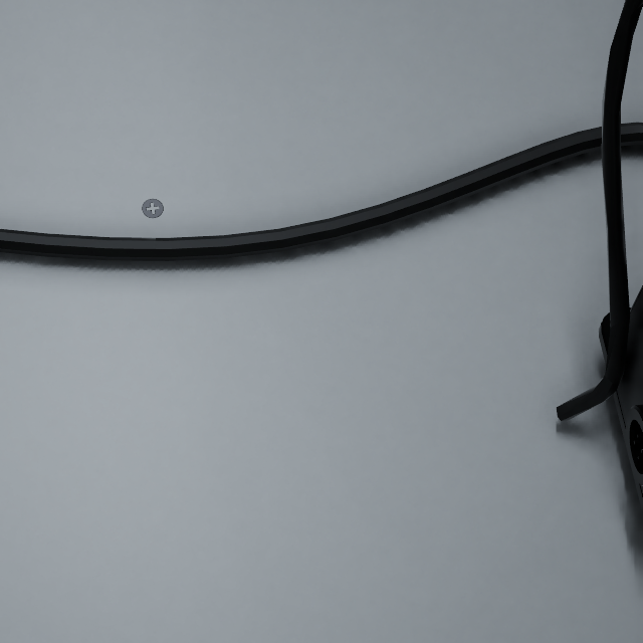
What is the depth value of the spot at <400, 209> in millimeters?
577
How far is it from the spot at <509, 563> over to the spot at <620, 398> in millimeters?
45
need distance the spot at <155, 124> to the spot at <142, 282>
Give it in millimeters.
42
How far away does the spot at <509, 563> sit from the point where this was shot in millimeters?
552
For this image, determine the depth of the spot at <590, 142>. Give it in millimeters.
588
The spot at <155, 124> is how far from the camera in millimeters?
588
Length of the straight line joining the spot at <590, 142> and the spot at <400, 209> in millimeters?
50
